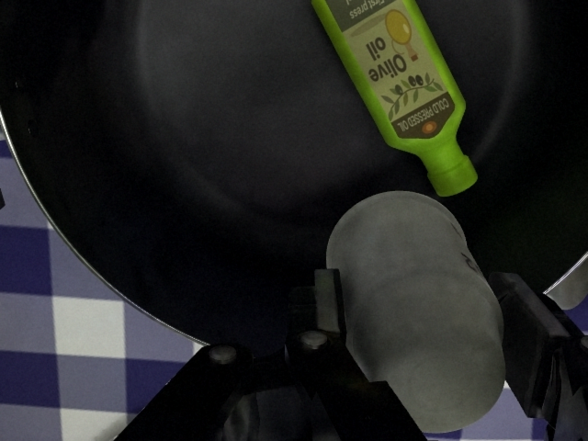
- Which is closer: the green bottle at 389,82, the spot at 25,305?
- the green bottle at 389,82
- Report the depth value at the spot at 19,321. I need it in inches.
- around 14.3 inches
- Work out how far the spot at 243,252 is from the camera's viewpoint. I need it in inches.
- around 12.9 inches
